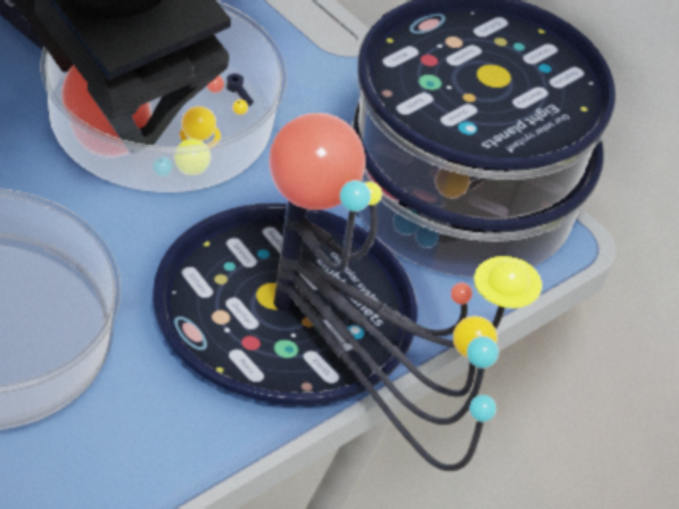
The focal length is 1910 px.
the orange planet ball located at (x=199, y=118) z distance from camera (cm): 96.8
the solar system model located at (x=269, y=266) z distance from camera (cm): 92.6
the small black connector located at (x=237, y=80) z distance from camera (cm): 101.1
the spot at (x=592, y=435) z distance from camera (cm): 109.1
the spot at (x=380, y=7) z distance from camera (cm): 108.2
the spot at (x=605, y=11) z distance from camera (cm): 93.8
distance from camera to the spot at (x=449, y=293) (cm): 93.1
